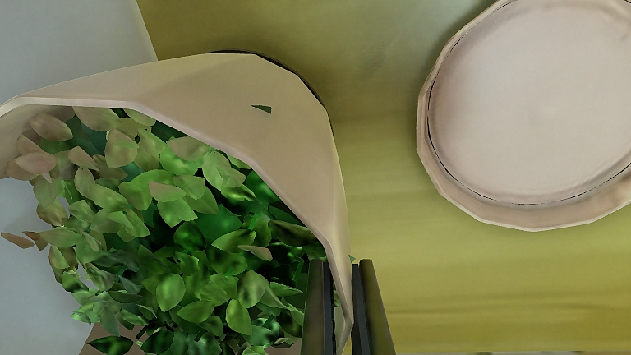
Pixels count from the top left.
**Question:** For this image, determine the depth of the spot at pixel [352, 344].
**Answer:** Roughly 13.8 cm

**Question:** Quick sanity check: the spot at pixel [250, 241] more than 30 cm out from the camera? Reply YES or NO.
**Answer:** NO

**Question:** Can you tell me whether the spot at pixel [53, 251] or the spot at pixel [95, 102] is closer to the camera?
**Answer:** The spot at pixel [95, 102]

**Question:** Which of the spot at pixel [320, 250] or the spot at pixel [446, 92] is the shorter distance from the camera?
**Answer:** The spot at pixel [320, 250]

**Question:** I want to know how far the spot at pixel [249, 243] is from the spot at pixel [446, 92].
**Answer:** Roughly 15.8 cm

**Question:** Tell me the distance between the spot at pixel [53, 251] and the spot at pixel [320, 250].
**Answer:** Roughly 10.1 cm

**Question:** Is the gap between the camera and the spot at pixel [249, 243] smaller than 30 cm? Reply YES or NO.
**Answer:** YES

